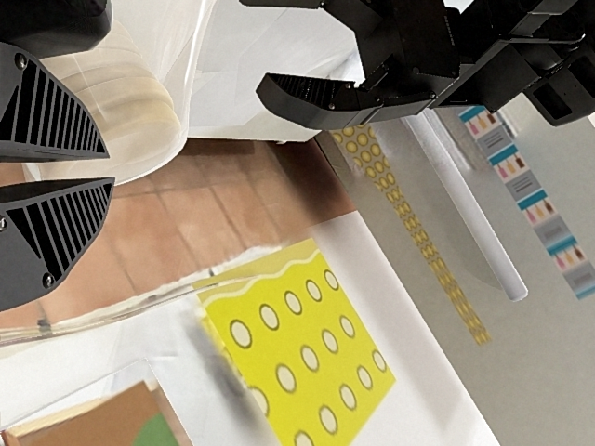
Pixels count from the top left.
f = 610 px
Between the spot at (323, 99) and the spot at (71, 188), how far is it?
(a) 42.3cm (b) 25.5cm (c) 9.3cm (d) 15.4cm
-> (b)
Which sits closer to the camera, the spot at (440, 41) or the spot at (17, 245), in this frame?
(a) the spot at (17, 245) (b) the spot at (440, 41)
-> (a)
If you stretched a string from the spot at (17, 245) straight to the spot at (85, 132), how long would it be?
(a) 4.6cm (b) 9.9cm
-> (a)
